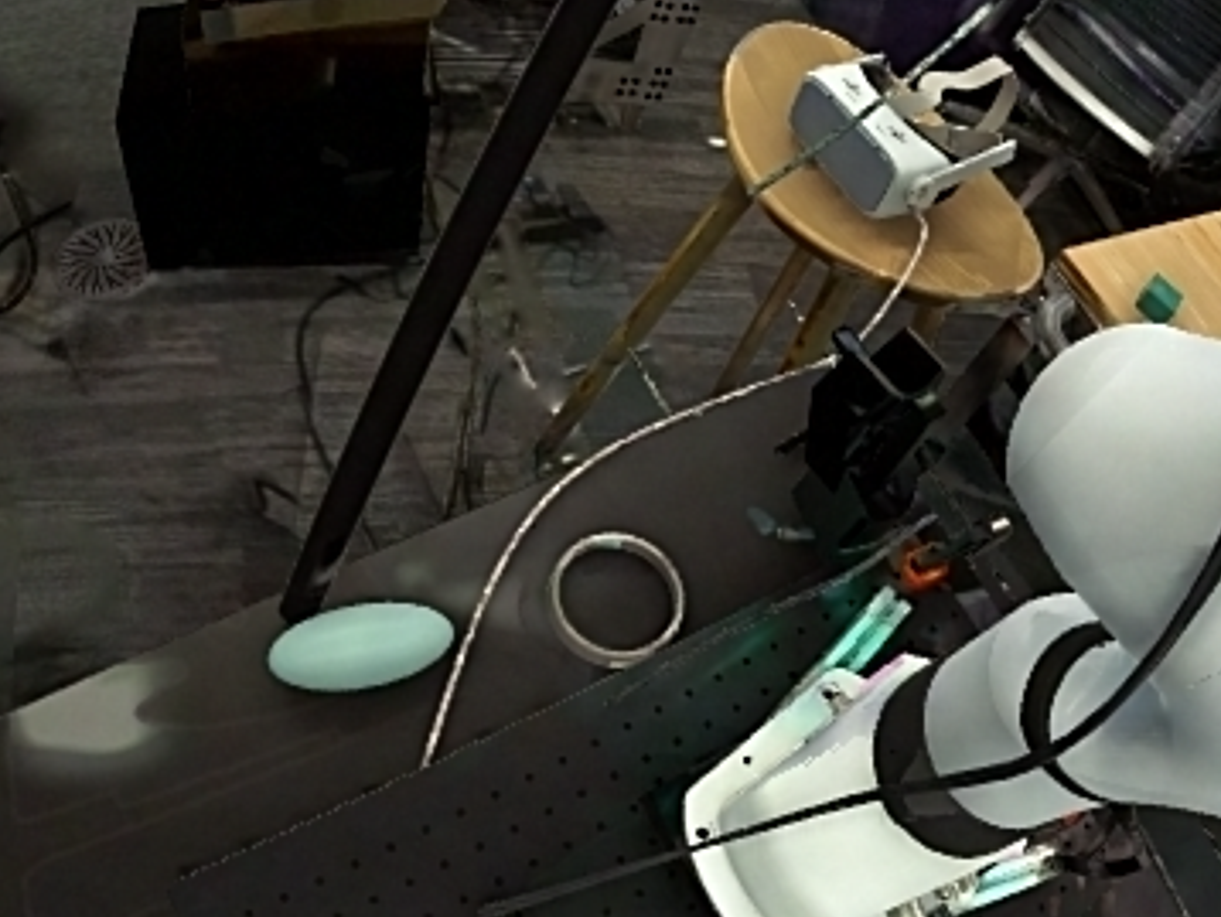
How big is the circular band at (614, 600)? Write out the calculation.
Actual span ~ 9.8 cm
Endpoints: (566, 552), (664, 650)
Apparent span = sqrt((664 - 566)**2 + (650 - 552)**2) = 139 px
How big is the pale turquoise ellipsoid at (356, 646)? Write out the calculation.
Actual span ~ 12.1 cm
Endpoints: (269, 661), (453, 631)
Apparent span = sqrt((453 - 269)**2 + (661 - 631)**2) = 186 px
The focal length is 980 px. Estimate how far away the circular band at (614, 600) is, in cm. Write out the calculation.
Depth = focal length * actual span / apparent span = 980 * 9.8 / 139 = 69.1 cm
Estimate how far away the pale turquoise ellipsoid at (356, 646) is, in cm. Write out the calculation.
Depth = focal length * actual span / apparent span = 980 * 12.1 / 186 = 63.8 cm
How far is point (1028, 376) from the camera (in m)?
0.84
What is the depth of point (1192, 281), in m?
0.80
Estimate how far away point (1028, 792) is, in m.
0.43
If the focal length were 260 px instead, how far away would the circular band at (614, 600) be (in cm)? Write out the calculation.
Depth = focal length * actual span / apparent span = 260 * 9.8 / 139 = 18.3 cm
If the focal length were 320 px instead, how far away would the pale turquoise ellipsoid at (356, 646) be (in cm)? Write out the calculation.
Depth = focal length * actual span / apparent span = 320 * 12.1 / 186 = 20.8 cm
